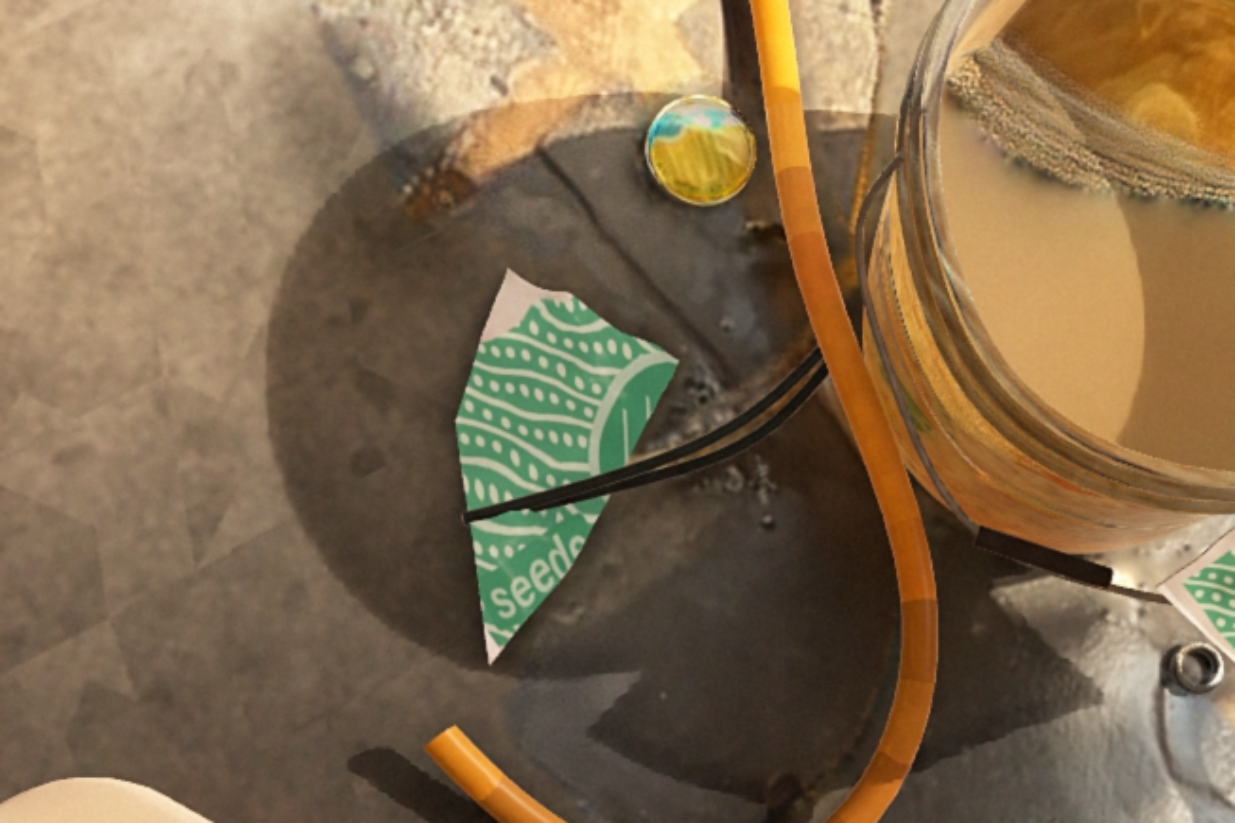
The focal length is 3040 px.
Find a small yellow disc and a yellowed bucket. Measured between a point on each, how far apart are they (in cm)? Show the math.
Small yellow disc: at (715, 137), depth ≈ 142.4 cm
Yellowed bucket: at (1205, 250), depth ≈ 130.8 cm
Gap across the image ≈ 21.9 cm
Depth gap = 142.4 - 130.8 = 11.6 cm
Straight-line distance = √(gap across the image² + depth gap²) = √(21.9² + 11.6²) = 24.8 cm
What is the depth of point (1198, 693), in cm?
139.7
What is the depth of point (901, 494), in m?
1.34
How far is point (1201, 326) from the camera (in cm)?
129.8
